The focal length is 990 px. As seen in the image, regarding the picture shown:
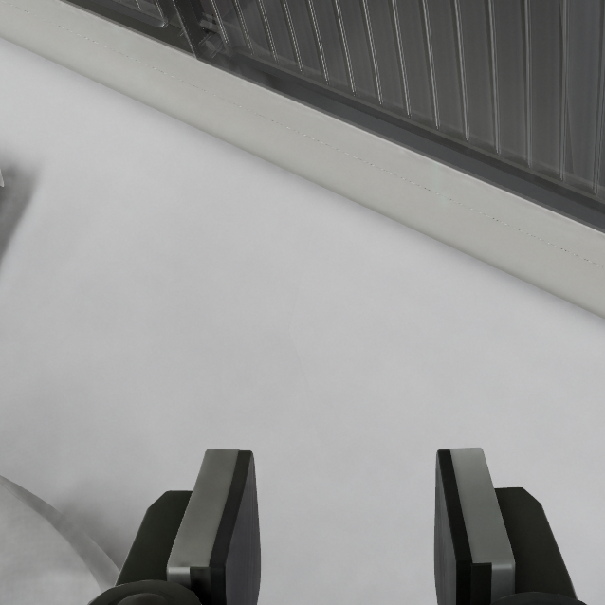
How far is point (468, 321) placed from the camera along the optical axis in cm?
34.7

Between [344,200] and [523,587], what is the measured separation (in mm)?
291

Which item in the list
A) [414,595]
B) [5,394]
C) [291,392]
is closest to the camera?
[414,595]

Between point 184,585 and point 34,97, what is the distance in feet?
1.276

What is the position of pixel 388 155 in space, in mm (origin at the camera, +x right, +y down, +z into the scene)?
(30, -51, 346)

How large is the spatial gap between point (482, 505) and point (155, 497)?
0.760 ft

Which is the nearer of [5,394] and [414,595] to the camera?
[414,595]

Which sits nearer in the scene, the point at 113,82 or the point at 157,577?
the point at 157,577

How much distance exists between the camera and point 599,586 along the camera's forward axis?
287 mm

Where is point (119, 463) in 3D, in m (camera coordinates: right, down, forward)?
(-0.063, 0.056, 0.346)

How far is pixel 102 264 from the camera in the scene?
0.397 m

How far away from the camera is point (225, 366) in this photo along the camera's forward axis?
359 mm

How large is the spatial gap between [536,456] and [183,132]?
209mm

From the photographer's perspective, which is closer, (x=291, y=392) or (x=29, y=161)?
(x=291, y=392)

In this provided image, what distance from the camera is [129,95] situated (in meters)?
0.444

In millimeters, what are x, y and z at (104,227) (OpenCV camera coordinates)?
(-79, -30, 408)

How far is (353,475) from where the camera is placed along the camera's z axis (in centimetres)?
32.4

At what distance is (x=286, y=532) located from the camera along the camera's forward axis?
12.53 inches

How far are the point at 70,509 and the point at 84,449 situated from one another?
2.2 cm

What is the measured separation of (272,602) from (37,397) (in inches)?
4.79

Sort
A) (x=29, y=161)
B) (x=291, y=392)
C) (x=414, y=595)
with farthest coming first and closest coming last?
(x=29, y=161) > (x=291, y=392) > (x=414, y=595)

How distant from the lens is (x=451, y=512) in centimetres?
11.8

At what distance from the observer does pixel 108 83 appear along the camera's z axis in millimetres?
449
